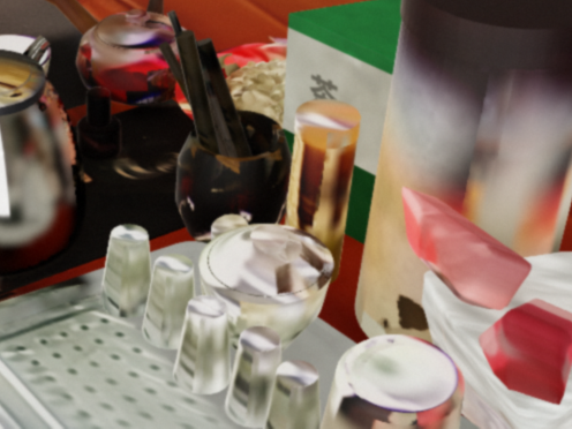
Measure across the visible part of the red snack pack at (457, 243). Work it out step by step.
Real size ≈ 4.4 cm
Endpoints: (436, 274), (472, 222)
Apparent size = sqrt((472 - 436)^2 + (274 - 222)^2) = 63 px
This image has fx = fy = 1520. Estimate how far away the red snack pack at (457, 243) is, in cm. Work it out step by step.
Distance = focal length * real size / apparent size = 1520 * 4.4 / 63 = 106.2 cm
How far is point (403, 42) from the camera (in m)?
1.050
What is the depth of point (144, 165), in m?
1.362
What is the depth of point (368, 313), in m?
1.158
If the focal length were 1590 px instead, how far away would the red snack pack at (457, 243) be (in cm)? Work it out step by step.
Distance = focal length * real size / apparent size = 1590 * 4.4 / 63 = 111.0 cm
